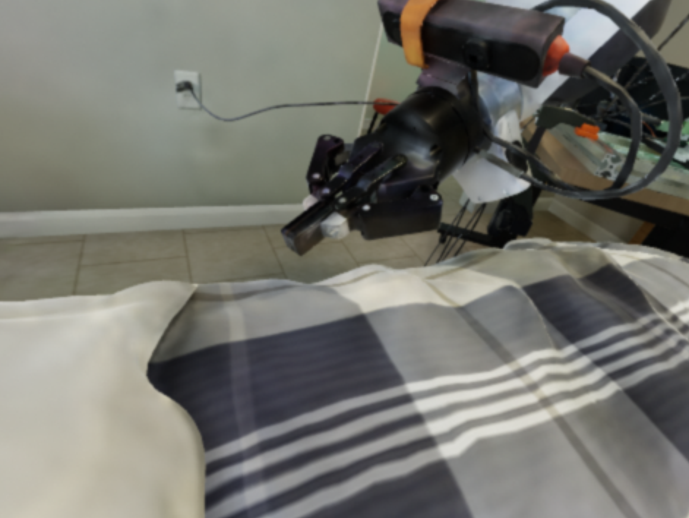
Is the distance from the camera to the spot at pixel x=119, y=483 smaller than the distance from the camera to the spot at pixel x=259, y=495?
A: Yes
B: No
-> A: Yes
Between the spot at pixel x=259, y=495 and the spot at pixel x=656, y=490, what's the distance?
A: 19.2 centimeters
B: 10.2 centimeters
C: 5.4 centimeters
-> A: 19.2 centimeters
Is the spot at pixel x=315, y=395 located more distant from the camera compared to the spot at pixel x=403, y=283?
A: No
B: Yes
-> A: No
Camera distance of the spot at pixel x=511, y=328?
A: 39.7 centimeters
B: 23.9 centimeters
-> B: 23.9 centimeters
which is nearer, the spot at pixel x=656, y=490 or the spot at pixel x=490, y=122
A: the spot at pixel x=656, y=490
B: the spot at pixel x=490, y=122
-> A: the spot at pixel x=656, y=490
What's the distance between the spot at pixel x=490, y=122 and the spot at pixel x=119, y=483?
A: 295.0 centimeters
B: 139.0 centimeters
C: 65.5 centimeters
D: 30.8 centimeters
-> D: 30.8 centimeters
